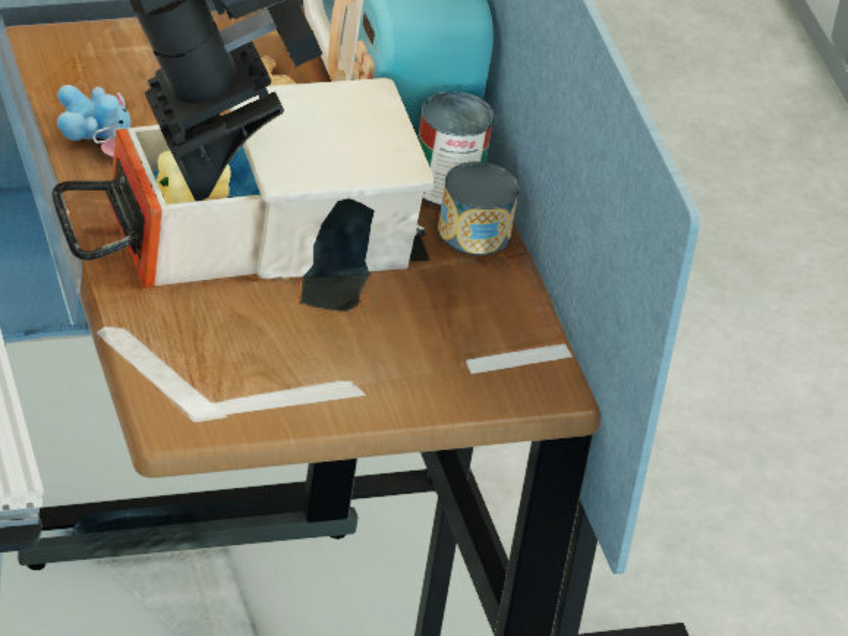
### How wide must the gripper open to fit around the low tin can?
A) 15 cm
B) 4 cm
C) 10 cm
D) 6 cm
D

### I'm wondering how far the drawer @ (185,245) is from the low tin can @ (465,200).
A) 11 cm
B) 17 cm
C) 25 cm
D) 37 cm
C

